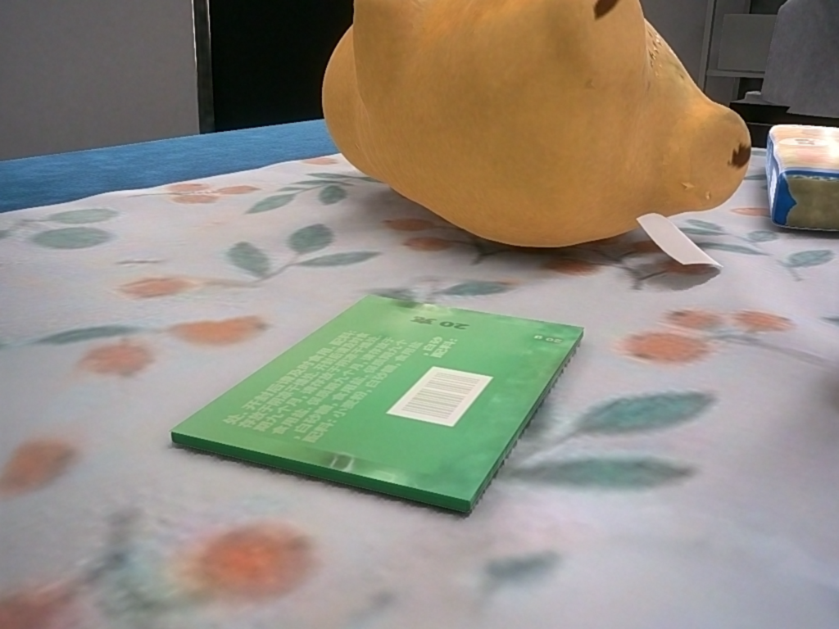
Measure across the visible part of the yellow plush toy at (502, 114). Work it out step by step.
Actual size: about 18.7 cm
Endpoints: (322, 94), (751, 142)
Apparent size = sqrt((751 - 322)^2 + (142 - 94)^2) = 432 px
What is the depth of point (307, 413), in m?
0.18
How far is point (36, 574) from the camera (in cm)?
13.4
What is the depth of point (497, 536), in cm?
14.5
